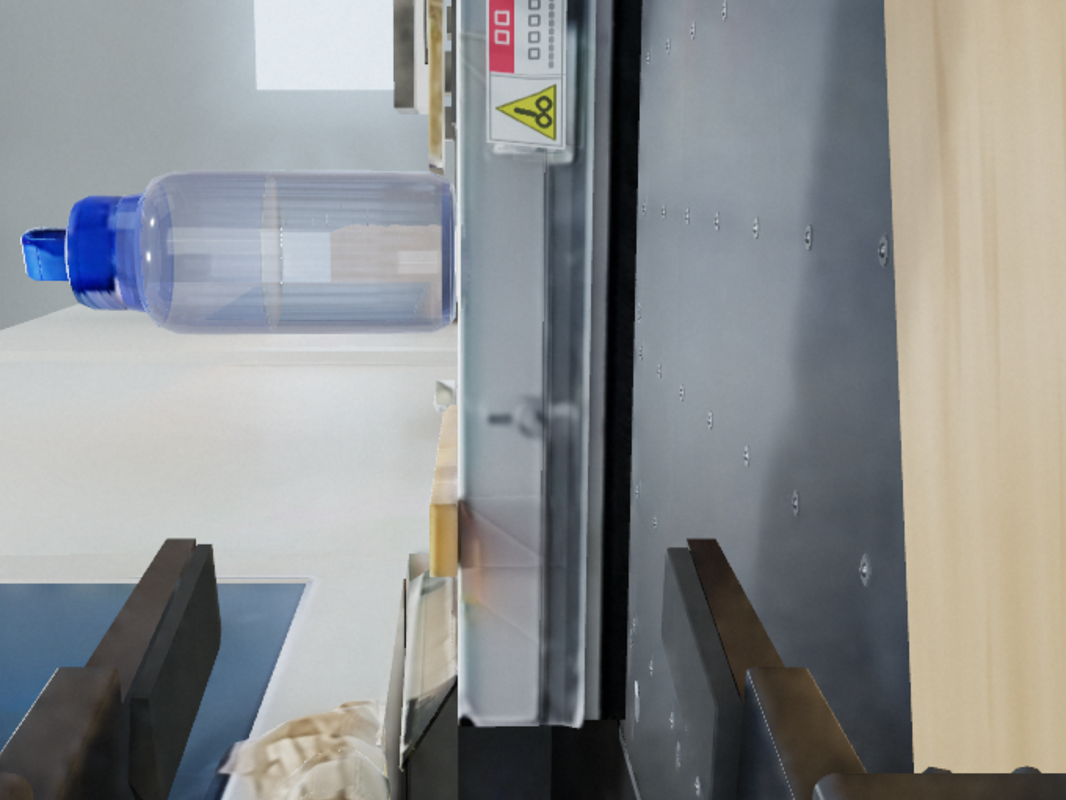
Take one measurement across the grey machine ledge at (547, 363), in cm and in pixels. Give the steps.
True size ~ 10.7 cm
Edge pixels: (458, 363), (633, 363)
Apparent size = 633 - 458 = 175 px
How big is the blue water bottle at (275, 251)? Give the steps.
True size ~ 20.5 cm
Edge pixels: (114, 251), (455, 251)
Apparent size = 455 - 114 = 341 px
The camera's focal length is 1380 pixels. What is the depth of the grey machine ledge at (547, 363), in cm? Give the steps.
Depth = focal length * true size / apparent size = 1380 * 10.7 / 175 = 84.4 cm
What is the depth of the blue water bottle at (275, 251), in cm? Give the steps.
Depth = focal length * true size / apparent size = 1380 * 20.5 / 341 = 83.0 cm
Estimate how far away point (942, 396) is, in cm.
27.9
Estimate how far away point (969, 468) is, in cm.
26.4
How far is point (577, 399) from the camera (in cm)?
83.1
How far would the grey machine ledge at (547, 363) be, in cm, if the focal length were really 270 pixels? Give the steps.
Depth = focal length * true size / apparent size = 270 * 10.7 / 175 = 16.5 cm
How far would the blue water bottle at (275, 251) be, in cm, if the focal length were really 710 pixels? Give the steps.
Depth = focal length * true size / apparent size = 710 * 20.5 / 341 = 42.7 cm
